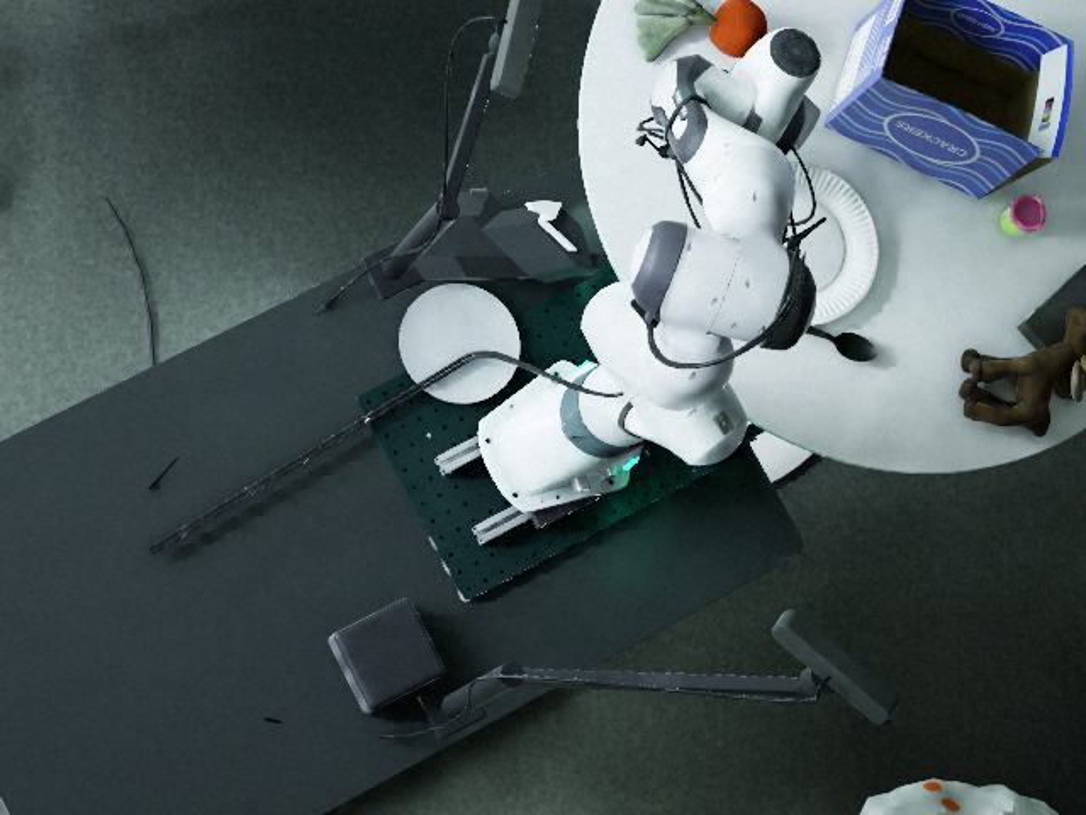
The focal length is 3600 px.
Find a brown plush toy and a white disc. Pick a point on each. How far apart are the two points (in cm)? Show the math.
Brown plush toy: pixel (1054, 374), depth ≈ 481.6 cm
White disc: pixel (438, 342), depth ≈ 478.4 cm
Gap in the image plane ≈ 82.5 cm
Depth gap = 481.6 − 478.4 = 3.2 cm
Straight-line distance = √(gap in the image plane² + depth gap²) = √(82.5² + 3.2²) = 82.6 cm
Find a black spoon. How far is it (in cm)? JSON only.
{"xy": [857, 347], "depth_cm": 480.9}
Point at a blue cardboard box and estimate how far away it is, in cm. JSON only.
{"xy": [986, 116], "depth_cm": 493.0}
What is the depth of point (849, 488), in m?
5.920
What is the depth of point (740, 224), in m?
4.145
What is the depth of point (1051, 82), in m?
4.753
